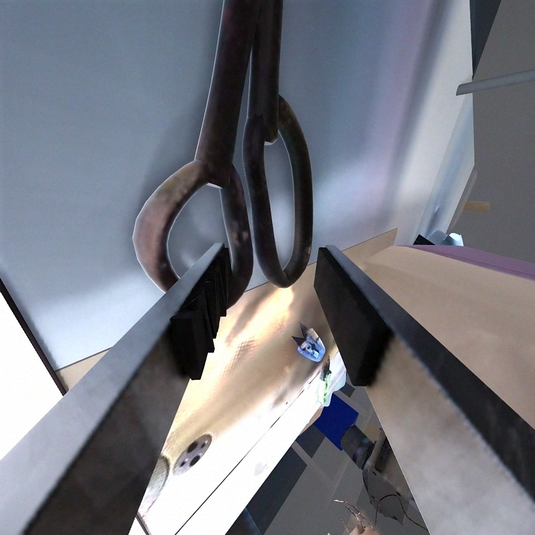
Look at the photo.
Tell me whether the jaws would still fall short of the small blue-white clip at 313,338 once pushed 3 cm along their axis.
yes
how far ahead of the gripper tips is the green thread snips along its axis
Answer in a sentence.
The green thread snips lie ahead of the gripper tips, along the gripper axis, by 10.2 cm.
tool tip to the surface at 513,284, in tool frame
Answer in a sentence.
The three-part move needed to put the fingertips on the surface at 513,284 is 26.7 cm to the right, 7.3 cm down and 11.3 cm forward.
Would you need to slide right to line up with the green thread snips?
yes
What is the fingertip distance to the surface at 432,261? Answer in a sentence.
From the fingertips, the distance to the surface at 432,261 comes to 27.2 cm.
Along the gripper's axis, how far is the black handled scissors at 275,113 ahead of the jaws? Answer in a sentence.
The remaining forward travel before the fingers are even with the black handled scissors is 1.5 cm.
Hey, is the surface at 456,262 within 80 cm of your fingertips right now?
yes
